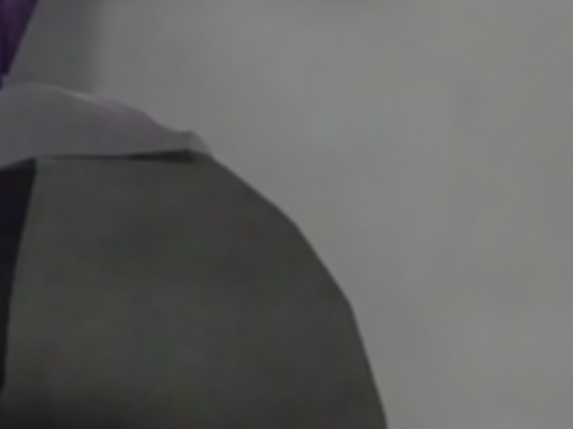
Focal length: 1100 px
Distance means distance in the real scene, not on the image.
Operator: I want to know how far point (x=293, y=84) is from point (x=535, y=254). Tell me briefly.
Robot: Just about 4.6 cm.
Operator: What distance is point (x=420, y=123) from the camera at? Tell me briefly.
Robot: Point (x=420, y=123) sits about 18.6 cm away.
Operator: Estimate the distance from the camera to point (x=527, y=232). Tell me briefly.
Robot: The camera is 18.1 cm from point (x=527, y=232).
